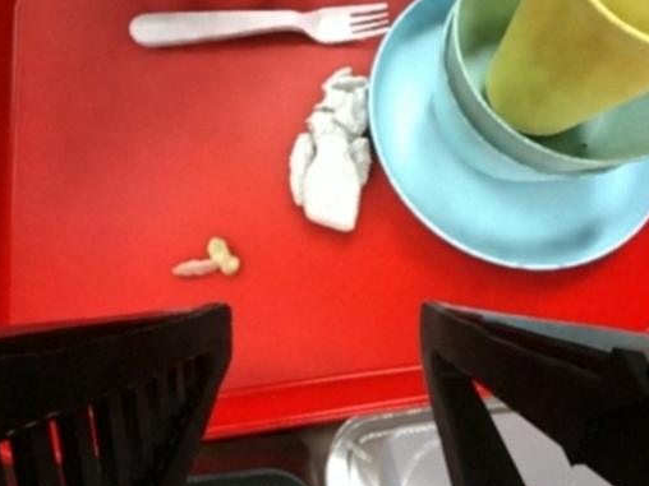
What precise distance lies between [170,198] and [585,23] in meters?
0.207

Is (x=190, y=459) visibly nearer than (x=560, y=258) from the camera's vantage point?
Yes

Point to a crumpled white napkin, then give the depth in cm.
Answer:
(339,177), 17.1 cm

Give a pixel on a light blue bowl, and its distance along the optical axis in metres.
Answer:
(454, 124), 0.159 metres

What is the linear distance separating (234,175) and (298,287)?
0.077m

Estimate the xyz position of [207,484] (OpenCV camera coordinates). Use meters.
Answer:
(-0.058, 0.123, 0.188)

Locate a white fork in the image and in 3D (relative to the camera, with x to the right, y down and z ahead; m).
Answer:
[157, 27], at (-0.100, -0.133, 0.199)

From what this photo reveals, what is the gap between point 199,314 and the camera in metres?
0.068

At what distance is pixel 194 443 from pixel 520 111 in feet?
0.593

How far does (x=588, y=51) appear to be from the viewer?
0.329ft

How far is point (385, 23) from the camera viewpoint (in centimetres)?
19.5

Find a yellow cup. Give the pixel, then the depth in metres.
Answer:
(616, 4), 0.134 metres

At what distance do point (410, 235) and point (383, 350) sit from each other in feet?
0.223

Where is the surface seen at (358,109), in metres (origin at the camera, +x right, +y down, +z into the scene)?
(0.021, -0.078, 0.181)

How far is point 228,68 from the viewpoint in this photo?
20.3 centimetres

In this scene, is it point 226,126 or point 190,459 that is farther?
point 226,126

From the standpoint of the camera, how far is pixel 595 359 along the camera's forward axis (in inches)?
0.98

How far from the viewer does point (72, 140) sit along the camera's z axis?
0.201m

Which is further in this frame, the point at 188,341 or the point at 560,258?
the point at 560,258

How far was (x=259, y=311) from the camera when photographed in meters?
0.193

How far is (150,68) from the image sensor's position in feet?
0.666
